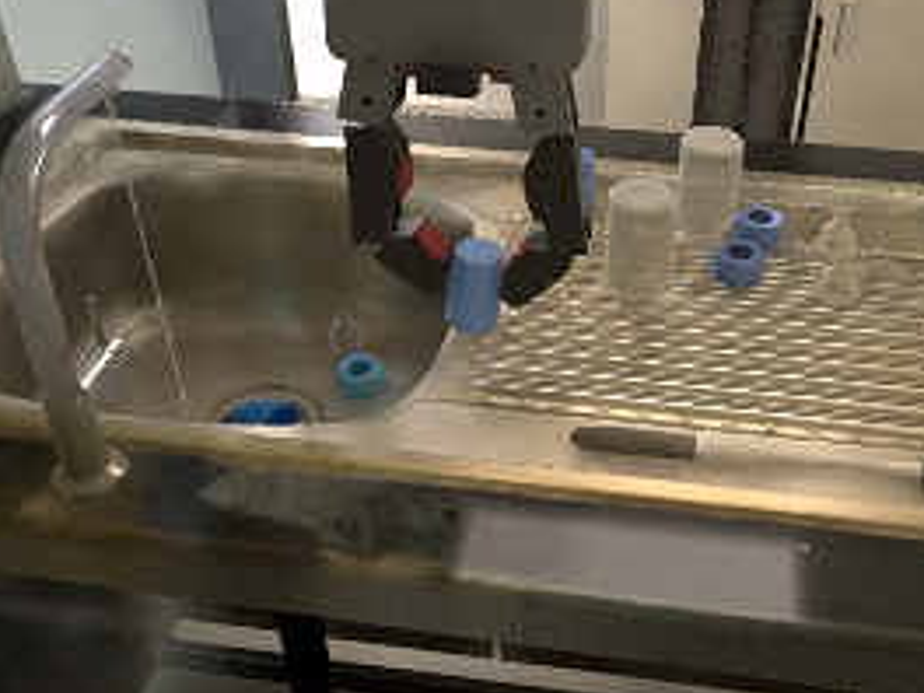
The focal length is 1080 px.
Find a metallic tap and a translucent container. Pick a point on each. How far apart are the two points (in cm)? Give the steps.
Metallic tap: at (19, 215), depth ≈ 60.4 cm
Translucent container: at (645, 239), depth ≈ 84.6 cm
Gap across the image ≈ 37.1 cm
Depth gap = 84.6 − 60.4 = 24.2 cm
Distance = √(gap across the image² + depth gap²) = √(37.1² + 24.2²) = 44.3 cm
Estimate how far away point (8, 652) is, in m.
1.250
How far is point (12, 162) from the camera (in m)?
0.607
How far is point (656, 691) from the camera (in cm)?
160.9
